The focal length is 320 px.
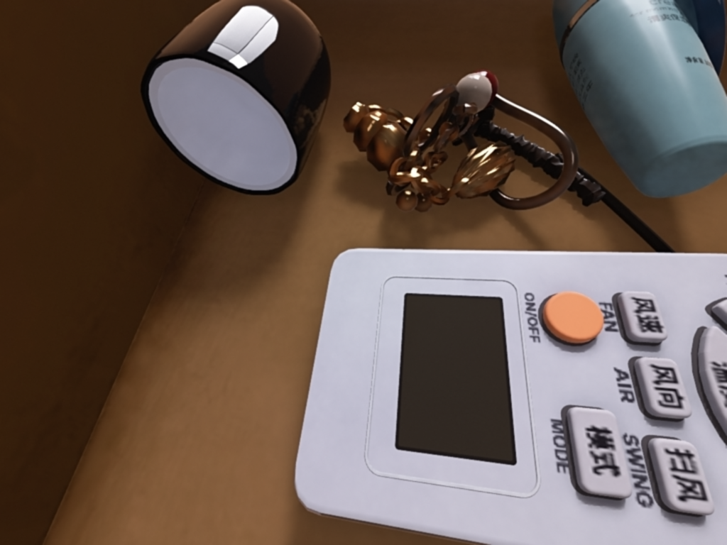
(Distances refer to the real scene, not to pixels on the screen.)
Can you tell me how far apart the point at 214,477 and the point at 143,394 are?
0.024 m

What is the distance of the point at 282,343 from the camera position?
0.071 m

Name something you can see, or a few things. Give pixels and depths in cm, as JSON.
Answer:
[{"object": "black round cap", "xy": [258, 64], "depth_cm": 6.3}]

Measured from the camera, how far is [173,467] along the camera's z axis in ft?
0.202

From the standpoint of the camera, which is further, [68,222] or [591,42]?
[591,42]

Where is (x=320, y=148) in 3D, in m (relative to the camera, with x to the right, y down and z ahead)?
(-0.013, -0.038, 0.099)

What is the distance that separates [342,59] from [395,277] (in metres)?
0.100

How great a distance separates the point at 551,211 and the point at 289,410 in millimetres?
79

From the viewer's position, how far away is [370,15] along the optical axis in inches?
5.24

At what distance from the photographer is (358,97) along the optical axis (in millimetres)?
109

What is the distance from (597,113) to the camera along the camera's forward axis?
3.28 inches

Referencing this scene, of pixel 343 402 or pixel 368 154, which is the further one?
pixel 368 154

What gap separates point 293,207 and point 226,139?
28mm

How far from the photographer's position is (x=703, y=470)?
1.63 inches

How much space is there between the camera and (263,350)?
0.233 ft

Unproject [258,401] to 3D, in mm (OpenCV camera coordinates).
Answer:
(-22, 26, 66)

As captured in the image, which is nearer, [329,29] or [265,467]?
[265,467]

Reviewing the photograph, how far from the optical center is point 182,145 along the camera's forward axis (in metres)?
0.081
